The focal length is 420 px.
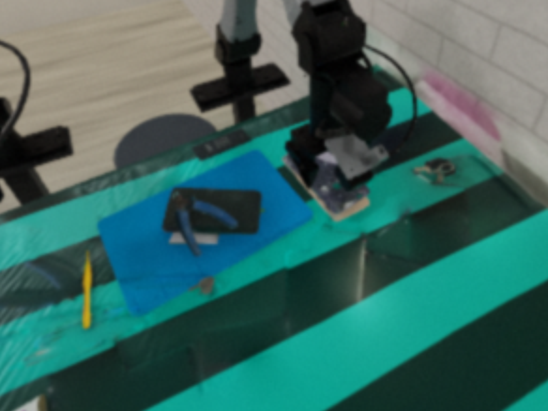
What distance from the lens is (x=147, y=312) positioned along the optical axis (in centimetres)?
59.8

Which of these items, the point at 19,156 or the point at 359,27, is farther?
the point at 19,156

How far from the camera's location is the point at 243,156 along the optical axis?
770 mm

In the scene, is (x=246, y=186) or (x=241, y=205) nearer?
(x=241, y=205)

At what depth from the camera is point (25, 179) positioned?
831 millimetres

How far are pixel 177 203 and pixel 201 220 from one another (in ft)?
0.16

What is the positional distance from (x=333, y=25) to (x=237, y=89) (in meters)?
0.43

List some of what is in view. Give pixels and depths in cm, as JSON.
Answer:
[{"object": "black phone", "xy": [239, 205], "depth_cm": 65.7}, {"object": "blue mat", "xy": [152, 278], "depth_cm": 62.8}, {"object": "blue handled cutters", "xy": [182, 228], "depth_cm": 64.5}]

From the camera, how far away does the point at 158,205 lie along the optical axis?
712mm

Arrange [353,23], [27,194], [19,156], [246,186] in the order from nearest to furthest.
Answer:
[353,23] < [246,186] < [19,156] < [27,194]

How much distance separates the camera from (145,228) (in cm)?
68.5

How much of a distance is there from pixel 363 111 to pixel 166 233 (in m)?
0.36

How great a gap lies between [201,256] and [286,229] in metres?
0.13

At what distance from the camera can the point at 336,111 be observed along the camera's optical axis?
0.52 meters

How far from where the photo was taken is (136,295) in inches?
24.17

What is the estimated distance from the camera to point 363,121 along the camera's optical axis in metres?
0.49

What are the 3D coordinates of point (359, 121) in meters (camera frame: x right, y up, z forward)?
(0.102, 0.101, 0.483)

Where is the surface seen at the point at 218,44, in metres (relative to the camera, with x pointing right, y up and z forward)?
(-0.109, 0.318, 0.786)
